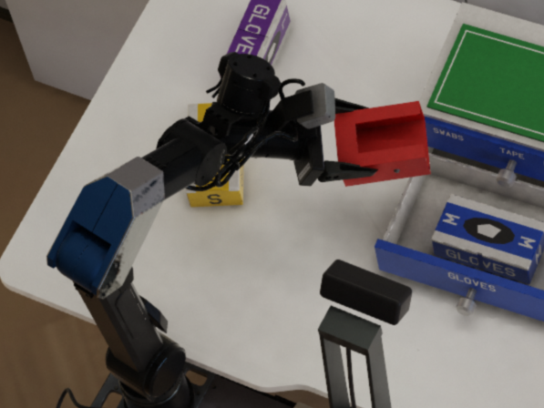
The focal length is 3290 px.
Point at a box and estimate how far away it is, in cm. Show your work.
Location: (508, 239)
Edge pixels: (438, 222), (542, 254)
Apparent span = sqrt((542 - 438)^2 + (254 - 222)^2) = 109 px
Real span ≈ 13.4 cm
Depth = focal length * real span / apparent span = 3290 * 13.4 / 109 = 404.5 cm
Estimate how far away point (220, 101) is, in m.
3.883
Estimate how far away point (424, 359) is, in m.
4.060
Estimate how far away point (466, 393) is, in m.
4.031
